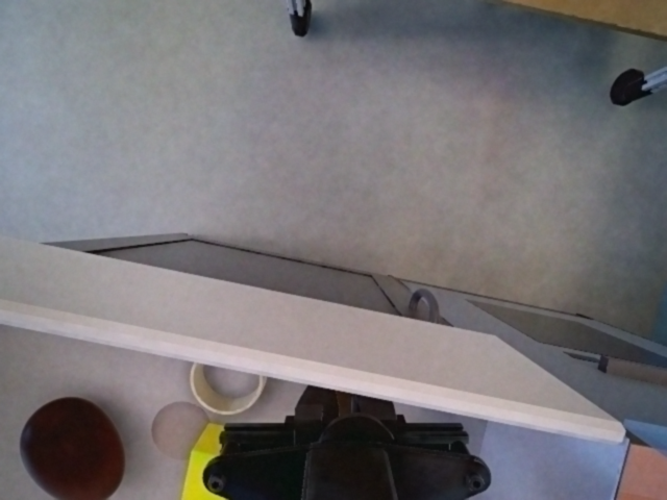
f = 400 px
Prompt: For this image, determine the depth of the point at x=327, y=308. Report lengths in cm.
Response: about 21.3cm

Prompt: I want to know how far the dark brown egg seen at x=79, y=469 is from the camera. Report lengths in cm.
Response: about 18.8cm

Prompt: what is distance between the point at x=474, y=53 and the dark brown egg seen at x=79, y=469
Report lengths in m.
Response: about 0.713m

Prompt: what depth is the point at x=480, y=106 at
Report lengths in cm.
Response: about 65.0cm

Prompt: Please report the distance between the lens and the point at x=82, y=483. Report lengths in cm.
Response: about 18.9cm

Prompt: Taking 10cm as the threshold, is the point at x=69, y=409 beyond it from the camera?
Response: yes

